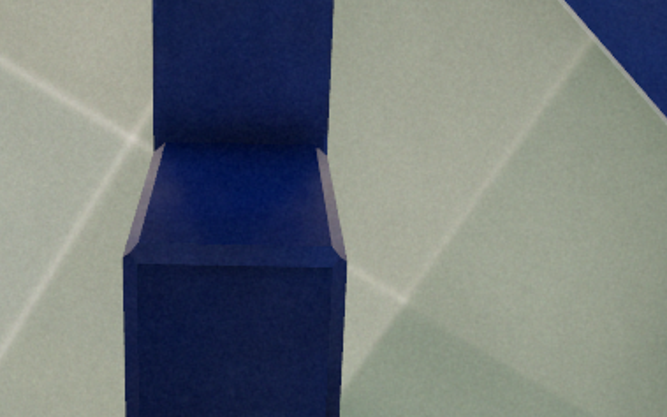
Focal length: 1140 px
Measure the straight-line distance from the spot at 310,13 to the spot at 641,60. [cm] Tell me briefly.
Just about 2.8 centimetres.
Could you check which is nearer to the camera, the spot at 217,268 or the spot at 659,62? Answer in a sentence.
The spot at 217,268 is in front.
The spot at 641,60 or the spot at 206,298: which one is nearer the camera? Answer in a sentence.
The spot at 206,298 is closest.
